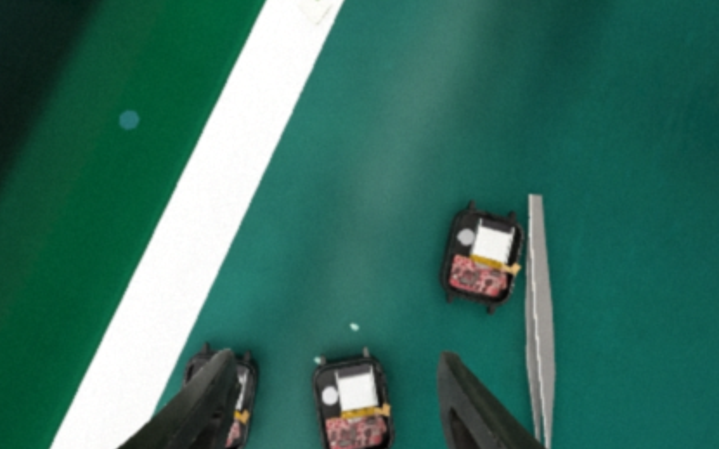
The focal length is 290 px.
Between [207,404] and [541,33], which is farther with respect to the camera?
[541,33]

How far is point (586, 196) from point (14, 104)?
32.7 centimetres

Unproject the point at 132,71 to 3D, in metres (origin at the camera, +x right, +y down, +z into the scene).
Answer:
(-0.132, -0.089, 0.157)

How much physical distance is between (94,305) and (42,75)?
5.35 inches

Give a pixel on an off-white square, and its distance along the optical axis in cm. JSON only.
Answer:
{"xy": [317, 4], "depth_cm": 16.1}

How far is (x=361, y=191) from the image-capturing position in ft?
0.530

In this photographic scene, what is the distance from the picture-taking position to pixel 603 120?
173 mm

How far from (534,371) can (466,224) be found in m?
0.084

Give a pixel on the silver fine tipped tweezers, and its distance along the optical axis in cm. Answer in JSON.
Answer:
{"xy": [544, 357], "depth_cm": 15.6}

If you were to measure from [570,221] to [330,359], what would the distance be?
15.0cm

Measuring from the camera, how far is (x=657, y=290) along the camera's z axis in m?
0.173

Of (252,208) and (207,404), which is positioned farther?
(252,208)

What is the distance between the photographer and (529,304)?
0.165 metres

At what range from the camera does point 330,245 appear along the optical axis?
0.160 meters

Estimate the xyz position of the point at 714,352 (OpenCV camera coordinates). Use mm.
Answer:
(188, 67, 174)

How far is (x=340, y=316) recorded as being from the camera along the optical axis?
0.159 meters

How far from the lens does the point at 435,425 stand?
162 mm

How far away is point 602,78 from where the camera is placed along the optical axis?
0.569ft
